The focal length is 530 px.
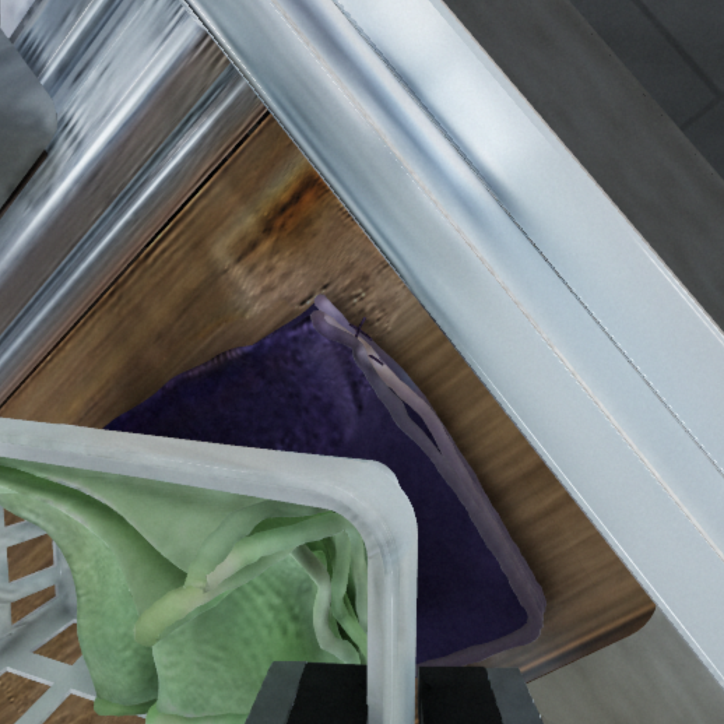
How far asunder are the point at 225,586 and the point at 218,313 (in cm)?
11.2

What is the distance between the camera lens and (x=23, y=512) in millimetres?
142

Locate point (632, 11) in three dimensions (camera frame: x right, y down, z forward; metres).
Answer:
(0.443, -0.573, 0.842)

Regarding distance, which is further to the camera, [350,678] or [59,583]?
[59,583]

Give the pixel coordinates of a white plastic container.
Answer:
[378, 519]

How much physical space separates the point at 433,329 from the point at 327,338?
2.9cm

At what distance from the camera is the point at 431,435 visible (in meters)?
0.142

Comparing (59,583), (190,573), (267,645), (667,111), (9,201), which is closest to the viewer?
(190,573)

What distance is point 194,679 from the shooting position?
10.9 centimetres

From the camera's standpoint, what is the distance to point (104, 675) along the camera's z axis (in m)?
0.132

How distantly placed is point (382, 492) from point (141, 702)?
4.42 inches

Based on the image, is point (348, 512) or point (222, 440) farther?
point (222, 440)

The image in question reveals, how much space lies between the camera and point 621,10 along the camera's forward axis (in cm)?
84.7

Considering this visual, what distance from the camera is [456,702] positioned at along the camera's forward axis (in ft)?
0.219

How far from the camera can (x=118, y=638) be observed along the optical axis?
0.433 feet

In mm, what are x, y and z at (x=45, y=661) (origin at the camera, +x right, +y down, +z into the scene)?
(-87, 83, 150)

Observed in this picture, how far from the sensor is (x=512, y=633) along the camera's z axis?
0.137m

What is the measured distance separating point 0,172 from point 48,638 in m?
0.129
